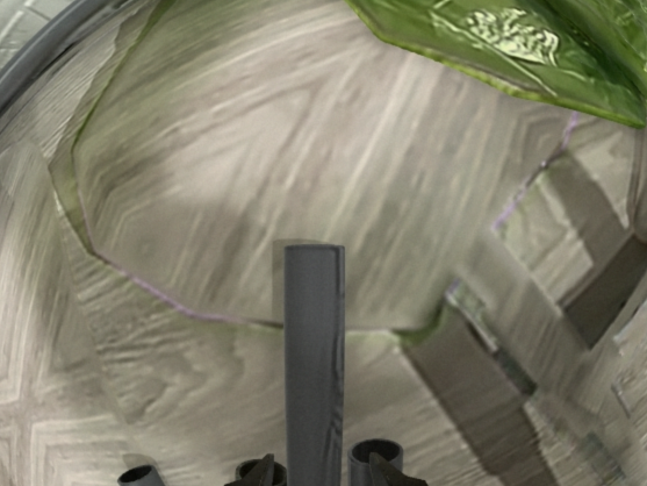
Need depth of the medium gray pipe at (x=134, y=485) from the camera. Its depth is about 5.1 inches.
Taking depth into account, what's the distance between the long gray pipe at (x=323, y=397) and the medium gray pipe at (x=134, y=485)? Around 5.2 inches.
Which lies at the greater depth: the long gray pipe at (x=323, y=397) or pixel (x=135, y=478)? The farther one is pixel (x=135, y=478).
